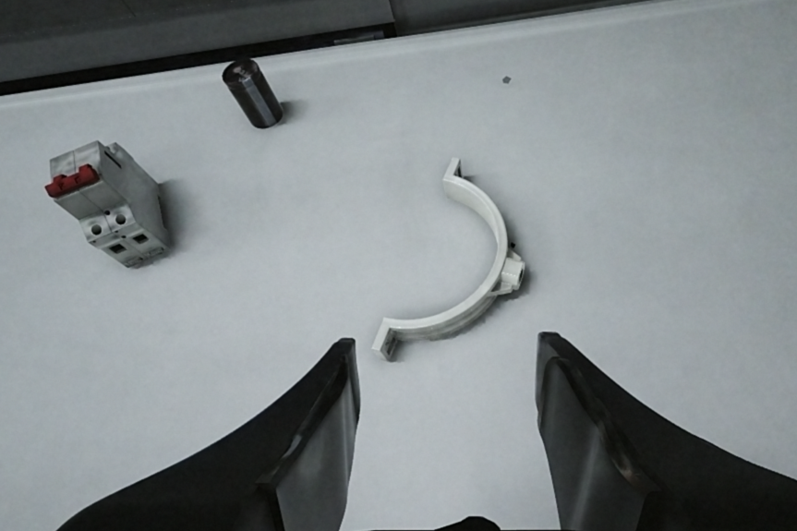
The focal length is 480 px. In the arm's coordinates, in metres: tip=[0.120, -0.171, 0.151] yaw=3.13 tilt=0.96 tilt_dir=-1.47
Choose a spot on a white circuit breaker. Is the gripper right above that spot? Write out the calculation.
White circuit breaker: at (92, 190)
Where the gripper would land: (488, 457)
Error right in the picture: about -0.248 m
Error up in the picture: about 0.167 m
Picture right, in the arm's axes = (cos(yaw), sin(yaw)) = (cos(3.13), sin(3.13)) = (-1.000, 0.012)
Picture up, in the arm's axes = (-sin(yaw), cos(yaw)) = (-0.012, -1.000)
Move = error right * picture right + error up * picture up = -0.248 * (-1.000, 0.012) + 0.167 * (-0.012, -1.000) = (0.246, -0.170) m
Goal = tip + move = (0.120, -0.171) + (0.246, -0.170) = (0.366, -0.341) m
Distance to move = sqrt(0.246^2 + (-0.170)^2) = 0.299 m
Lined up (within 0.02 m)? 0.299 >= 0.02, so no
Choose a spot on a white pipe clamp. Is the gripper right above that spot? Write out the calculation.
White pipe clamp: at (444, 324)
Where the gripper would land: (488, 457)
Error right in the picture: about -0.023 m
Error up in the picture: about 0.078 m
Picture right, in the arm's axes = (cos(yaw), sin(yaw)) = (cos(3.13), sin(3.13)) = (-1.000, 0.012)
Picture up, in the arm's axes = (-sin(yaw), cos(yaw)) = (-0.012, -1.000)
Move = error right * picture right + error up * picture up = -0.023 * (-1.000, 0.012) + 0.078 * (-0.012, -1.000) = (0.022, -0.078) m
Goal = tip + move = (0.120, -0.171) + (0.022, -0.078) = (0.142, -0.249) m
Distance to move = sqrt(0.022^2 + (-0.078)^2) = 0.081 m
Lined up (within 0.02 m)? 0.081 >= 0.02, so no
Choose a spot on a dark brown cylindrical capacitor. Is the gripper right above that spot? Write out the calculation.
Dark brown cylindrical capacitor: at (248, 88)
Where the gripper would land: (488, 457)
Error right in the picture: about -0.171 m
Error up in the picture: about 0.276 m
Picture right, in the arm's axes = (cos(yaw), sin(yaw)) = (cos(3.13), sin(3.13)) = (-1.000, 0.012)
Picture up, in the arm's axes = (-sin(yaw), cos(yaw)) = (-0.012, -1.000)
Move = error right * picture right + error up * picture up = -0.171 * (-1.000, 0.012) + 0.276 * (-0.012, -1.000) = (0.168, -0.278) m
Goal = tip + move = (0.120, -0.171) + (0.168, -0.278) = (0.288, -0.449) m
Distance to move = sqrt(0.168^2 + (-0.278)^2) = 0.325 m
Lined up (within 0.02 m)? 0.325 >= 0.02, so no
